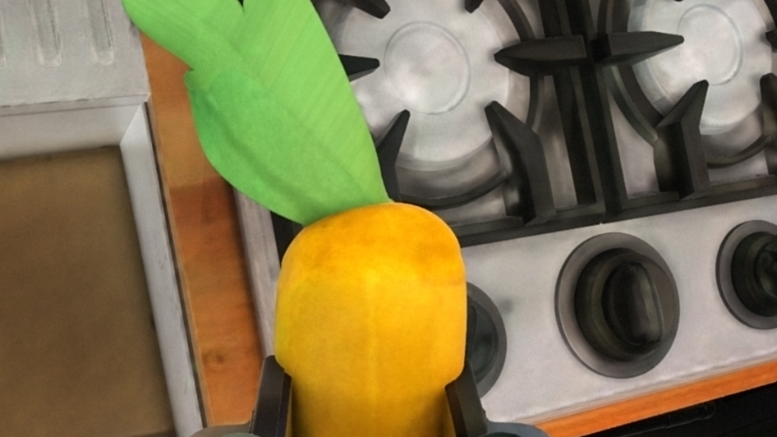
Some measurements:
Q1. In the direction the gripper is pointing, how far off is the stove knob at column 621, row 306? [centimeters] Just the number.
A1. 13.8

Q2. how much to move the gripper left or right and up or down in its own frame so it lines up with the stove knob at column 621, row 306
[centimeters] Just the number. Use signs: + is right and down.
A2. [10.2, 3.4]

